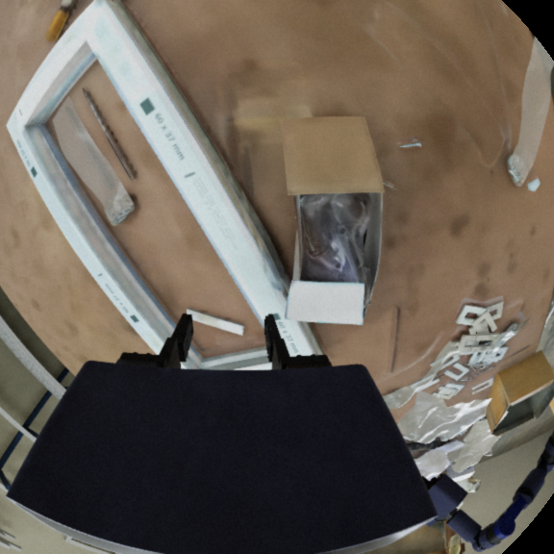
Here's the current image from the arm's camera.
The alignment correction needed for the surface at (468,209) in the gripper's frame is 0.266 m right and 0.098 m up.
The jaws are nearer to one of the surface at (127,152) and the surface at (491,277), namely the surface at (127,152).
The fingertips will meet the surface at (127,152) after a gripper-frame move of 0.126 m left, 0.142 m up and 0.141 m forward.
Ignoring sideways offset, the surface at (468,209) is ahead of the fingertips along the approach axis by 0.054 m.
